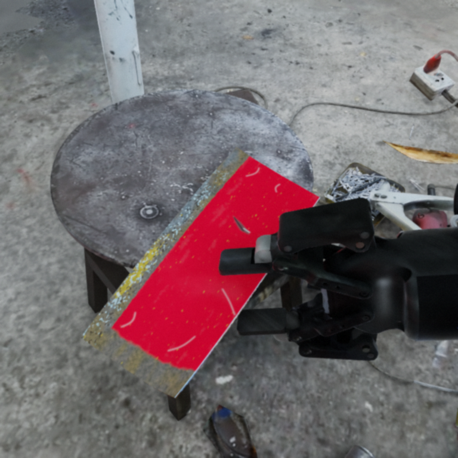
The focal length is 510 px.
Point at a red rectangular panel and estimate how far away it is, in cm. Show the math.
Position in the image: (237, 204)
Edges: (159, 236), (246, 302)
Apparent size = √((246 - 159)² + (302 - 236)²) = 109 px
Actual size ≈ 8.7 cm
Distance = focal length · actual size / apparent size = 510 · 8.7 / 109 = 40.7 cm
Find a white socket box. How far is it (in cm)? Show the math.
Position in the image: (427, 81)
Edges: (423, 66), (441, 92)
Apparent size = √((441 - 423)² + (92 - 66)²) = 32 px
Actual size ≈ 6.0 cm
Distance = focal length · actual size / apparent size = 510 · 6.0 / 32 = 95.6 cm
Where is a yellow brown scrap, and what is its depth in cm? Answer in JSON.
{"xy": [423, 157], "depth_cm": 89.8}
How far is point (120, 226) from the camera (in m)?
0.42
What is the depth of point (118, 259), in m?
0.40
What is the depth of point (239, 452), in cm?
55.1
